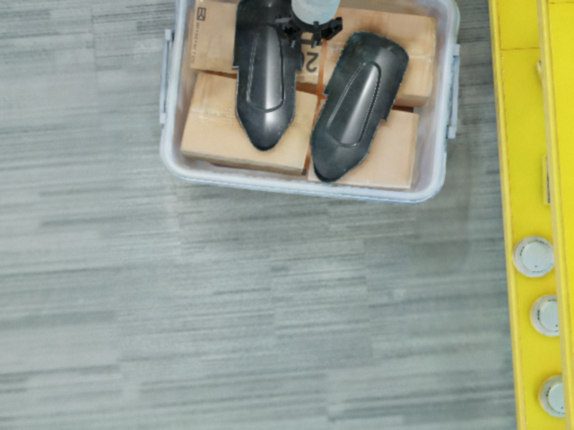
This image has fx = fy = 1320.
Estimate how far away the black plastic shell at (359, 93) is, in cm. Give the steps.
Physical size ≈ 32.7 cm
Edges: (324, 182), (382, 36)
Apparent size = √((382 - 324)² + (182 - 36)²) = 157 px
Depth = focal length × physical size / apparent size = 1320 × 32.7 / 157 = 274.9 cm
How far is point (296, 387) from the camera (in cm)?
325.5
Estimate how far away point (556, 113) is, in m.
2.525
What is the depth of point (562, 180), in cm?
251.9
